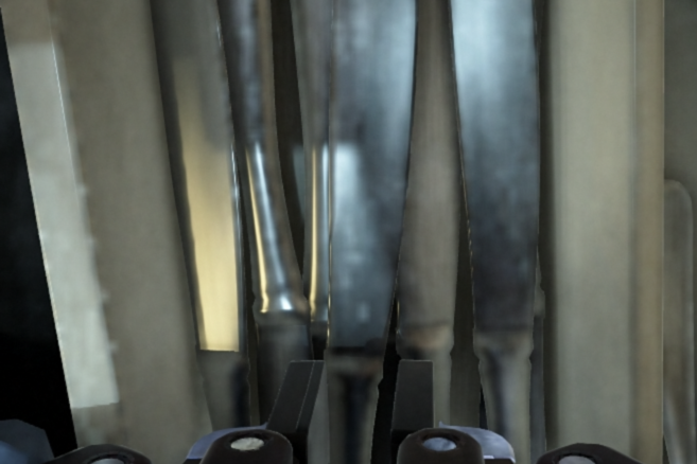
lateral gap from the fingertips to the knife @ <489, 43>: right 0.025 m
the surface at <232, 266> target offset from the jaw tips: left 0.026 m, then up 0.027 m, then forward 0.008 m
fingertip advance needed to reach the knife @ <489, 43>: 0.012 m
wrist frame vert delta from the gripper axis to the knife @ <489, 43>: up 0.071 m
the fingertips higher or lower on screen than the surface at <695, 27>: lower
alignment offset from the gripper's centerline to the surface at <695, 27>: right 0.069 m, then up 0.075 m
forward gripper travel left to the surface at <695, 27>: 0.023 m
